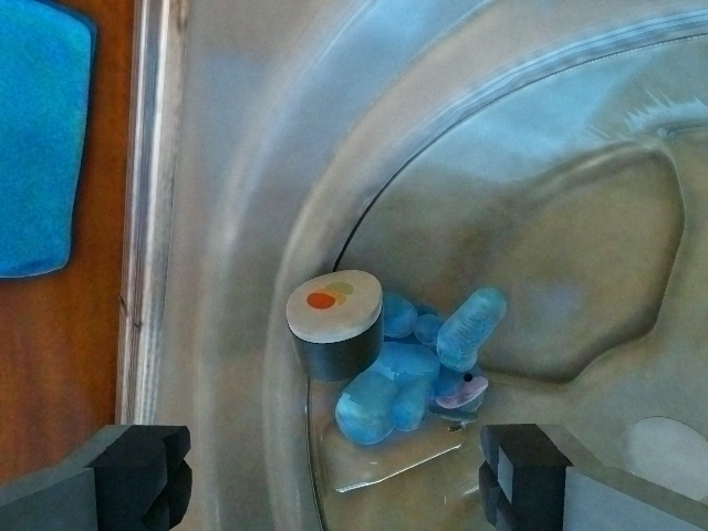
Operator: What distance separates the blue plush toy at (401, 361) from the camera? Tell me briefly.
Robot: The blue plush toy at (401, 361) sits 18.3 cm from the camera.
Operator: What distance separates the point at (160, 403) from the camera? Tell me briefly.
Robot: The point at (160, 403) sits 21.0 cm from the camera.
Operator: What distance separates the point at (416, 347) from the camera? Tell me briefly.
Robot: The point at (416, 347) sits 19.3 cm from the camera.
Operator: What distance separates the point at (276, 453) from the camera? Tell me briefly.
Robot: The point at (276, 453) sits 18.6 cm from the camera.
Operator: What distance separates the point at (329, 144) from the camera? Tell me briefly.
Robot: The point at (329, 144) sits 14.0 cm from the camera.
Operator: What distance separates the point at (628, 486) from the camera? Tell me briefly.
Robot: The point at (628, 486) sits 6.2 cm from the camera.
